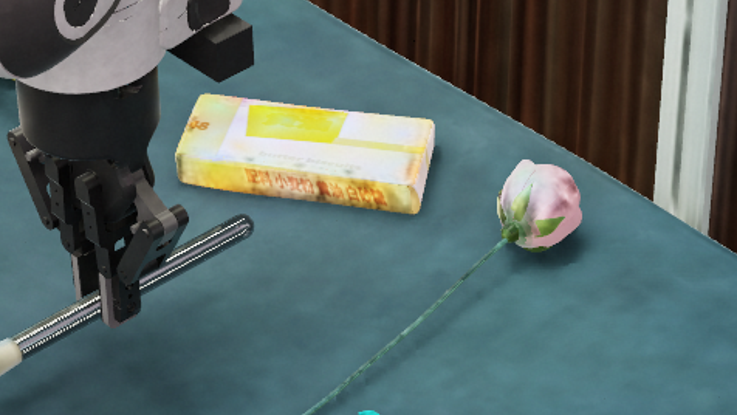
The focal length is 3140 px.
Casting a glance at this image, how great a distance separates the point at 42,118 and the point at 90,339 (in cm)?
18.1

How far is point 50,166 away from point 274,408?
18.1 centimetres

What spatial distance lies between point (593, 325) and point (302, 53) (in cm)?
32.7

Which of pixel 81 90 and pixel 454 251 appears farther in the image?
pixel 454 251

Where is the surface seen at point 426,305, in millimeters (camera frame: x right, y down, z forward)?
(33, 56, 1795)

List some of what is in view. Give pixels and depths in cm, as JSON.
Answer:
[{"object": "pink rose", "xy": [553, 214], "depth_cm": 181.2}, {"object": "yellow packet", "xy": [217, 147], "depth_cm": 188.5}]

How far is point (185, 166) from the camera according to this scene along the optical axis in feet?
6.173

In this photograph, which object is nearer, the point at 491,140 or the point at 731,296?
the point at 731,296

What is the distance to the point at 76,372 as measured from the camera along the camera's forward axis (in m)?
1.746

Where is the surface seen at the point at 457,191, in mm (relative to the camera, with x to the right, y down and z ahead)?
(53, -10, 1885)

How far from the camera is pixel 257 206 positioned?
6.142ft

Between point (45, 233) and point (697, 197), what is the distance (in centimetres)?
41.4

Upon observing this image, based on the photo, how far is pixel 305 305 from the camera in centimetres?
179.5

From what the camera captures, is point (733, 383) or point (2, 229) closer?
point (733, 383)

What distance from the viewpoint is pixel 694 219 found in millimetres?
1979

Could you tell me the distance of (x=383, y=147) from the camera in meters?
1.885

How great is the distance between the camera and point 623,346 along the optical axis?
176.5 cm

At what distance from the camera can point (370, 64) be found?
1996mm
